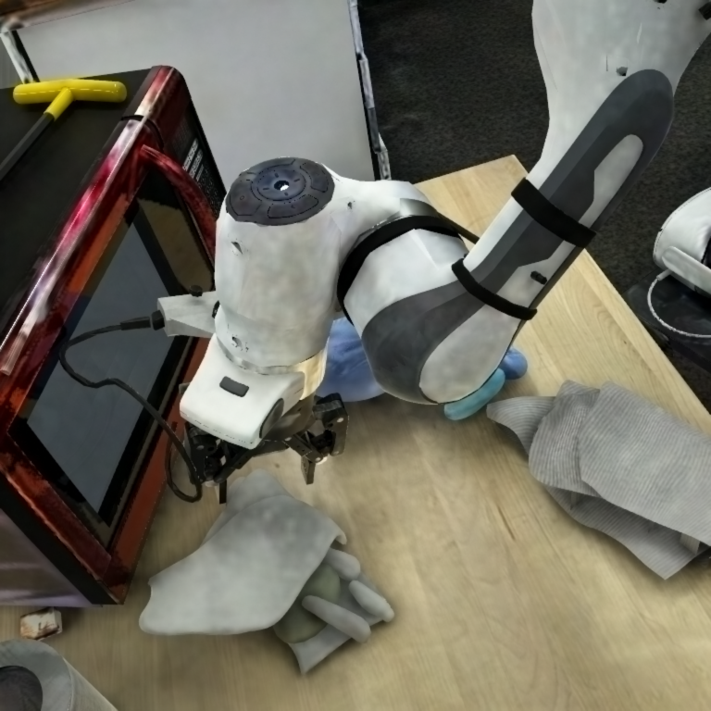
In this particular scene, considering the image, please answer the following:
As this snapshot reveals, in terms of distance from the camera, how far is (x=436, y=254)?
54.9 cm

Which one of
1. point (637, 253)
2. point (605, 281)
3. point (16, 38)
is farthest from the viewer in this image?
point (637, 253)

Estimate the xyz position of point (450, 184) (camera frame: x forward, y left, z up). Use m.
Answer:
(1.116, -0.129, 0.231)

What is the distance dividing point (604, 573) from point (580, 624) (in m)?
0.052

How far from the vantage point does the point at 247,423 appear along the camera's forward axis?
58.9cm

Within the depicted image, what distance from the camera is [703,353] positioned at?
3.279 ft

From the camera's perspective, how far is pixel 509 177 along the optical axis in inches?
43.52

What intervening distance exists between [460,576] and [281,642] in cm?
16.6

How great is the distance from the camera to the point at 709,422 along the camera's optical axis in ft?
2.603

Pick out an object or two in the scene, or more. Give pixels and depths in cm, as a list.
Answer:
- light grey cloth [212, 592]: 68.7 cm
- grey folded cloth [590, 460]: 72.5 cm

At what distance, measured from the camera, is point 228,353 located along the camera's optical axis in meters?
0.608

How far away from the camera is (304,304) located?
561mm

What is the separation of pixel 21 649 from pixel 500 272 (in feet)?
1.378

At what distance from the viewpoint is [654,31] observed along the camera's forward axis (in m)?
0.479

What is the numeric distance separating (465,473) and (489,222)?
15.07 inches

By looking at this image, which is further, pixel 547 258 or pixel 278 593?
pixel 278 593

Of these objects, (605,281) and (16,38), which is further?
(16,38)

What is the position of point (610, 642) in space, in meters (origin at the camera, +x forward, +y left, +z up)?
(0.668, -0.207, -0.233)
